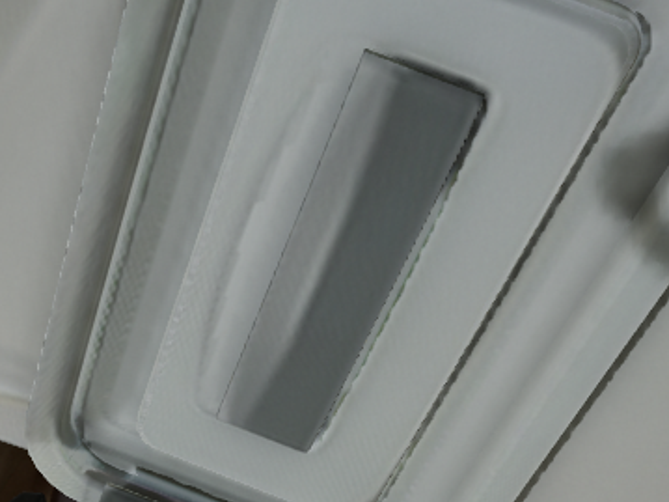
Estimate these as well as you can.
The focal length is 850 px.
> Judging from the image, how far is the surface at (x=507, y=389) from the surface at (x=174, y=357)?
0.099 m
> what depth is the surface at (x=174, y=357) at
0.257 m
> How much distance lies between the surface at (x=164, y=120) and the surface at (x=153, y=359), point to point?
0.081 m
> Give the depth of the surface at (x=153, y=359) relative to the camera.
0.267 m
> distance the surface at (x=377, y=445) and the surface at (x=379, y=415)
0.012 m
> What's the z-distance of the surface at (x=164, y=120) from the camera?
0.227 m
